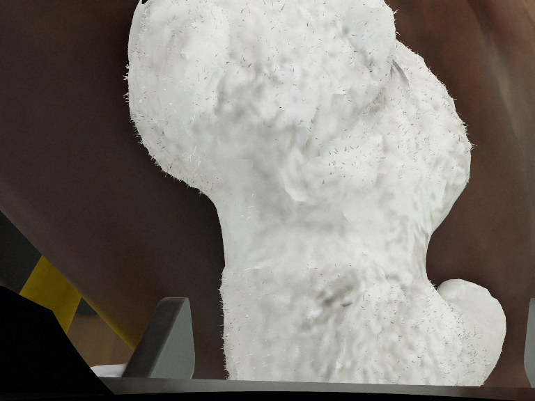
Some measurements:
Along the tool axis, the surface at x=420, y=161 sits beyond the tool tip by 24 mm.
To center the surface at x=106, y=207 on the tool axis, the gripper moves 89 mm left and 4 mm up.
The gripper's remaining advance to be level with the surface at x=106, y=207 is 60 mm.
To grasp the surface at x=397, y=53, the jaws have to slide right.
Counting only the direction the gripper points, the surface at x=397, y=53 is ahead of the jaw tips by 56 mm.
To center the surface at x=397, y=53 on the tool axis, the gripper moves 12 mm right and 59 mm up.
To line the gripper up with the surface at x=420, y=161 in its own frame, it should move 18 mm right and 33 mm up.
